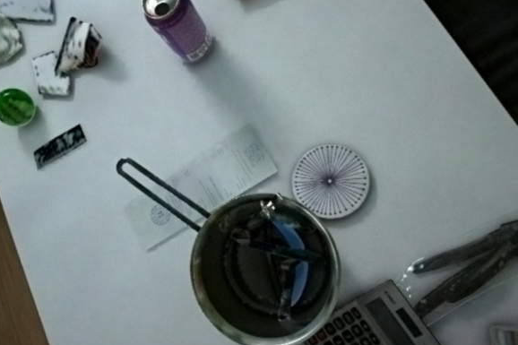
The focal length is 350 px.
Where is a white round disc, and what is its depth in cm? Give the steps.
Position in the image: (321, 173)
Edges: (301, 157), (361, 204)
Size in pixels = √((361 - 301)² + (204 - 157)²) = 76 px
Actual size ≈ 10.3 cm
Depth = focal length · actual size / size in pixels = 350 · 10.3 / 76 = 47.4 cm
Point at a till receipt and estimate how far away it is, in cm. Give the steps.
Position in the image: (237, 163)
Edges: (207, 151), (236, 196)
Size in pixels = √((236 - 207)² + (196 - 151)²) = 54 px
Actual size ≈ 8.5 cm
Depth = focal length · actual size / size in pixels = 350 · 8.5 / 54 = 55.1 cm
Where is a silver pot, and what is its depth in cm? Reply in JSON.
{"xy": [251, 304], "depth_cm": 49.2}
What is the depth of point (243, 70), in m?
0.542
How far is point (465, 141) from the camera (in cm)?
44.7
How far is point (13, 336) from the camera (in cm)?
148.1
